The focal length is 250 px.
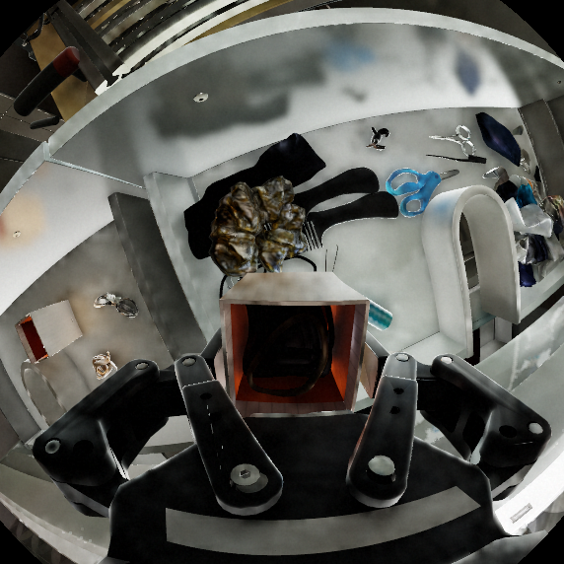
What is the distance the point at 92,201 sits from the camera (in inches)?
8.14

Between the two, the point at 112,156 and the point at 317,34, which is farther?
the point at 112,156

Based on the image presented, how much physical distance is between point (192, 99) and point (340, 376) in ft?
0.678

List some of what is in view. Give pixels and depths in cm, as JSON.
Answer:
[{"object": "dark blue pouch", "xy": [496, 140], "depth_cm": 23.8}, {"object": "box", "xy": [37, 328], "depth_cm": 23.5}, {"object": "black utensil", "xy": [359, 208], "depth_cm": 28.5}]

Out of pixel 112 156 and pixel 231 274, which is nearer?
pixel 112 156

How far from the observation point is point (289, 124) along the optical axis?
239mm

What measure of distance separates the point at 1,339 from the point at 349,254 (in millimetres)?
818

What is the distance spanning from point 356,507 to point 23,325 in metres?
0.490

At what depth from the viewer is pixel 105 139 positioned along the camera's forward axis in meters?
0.127

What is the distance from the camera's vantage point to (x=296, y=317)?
0.136 m

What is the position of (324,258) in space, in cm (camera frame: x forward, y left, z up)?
(30.4, -5.3, 2.9)

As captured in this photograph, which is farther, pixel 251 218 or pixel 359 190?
pixel 359 190

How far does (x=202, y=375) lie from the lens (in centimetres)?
7.6

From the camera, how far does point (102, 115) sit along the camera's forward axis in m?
0.102

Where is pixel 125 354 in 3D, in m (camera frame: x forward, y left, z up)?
(0.334, 0.250, -0.114)

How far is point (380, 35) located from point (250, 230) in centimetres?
20.6

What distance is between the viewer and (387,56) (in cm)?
13.4

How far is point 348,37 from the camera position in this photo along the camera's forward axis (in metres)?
0.108
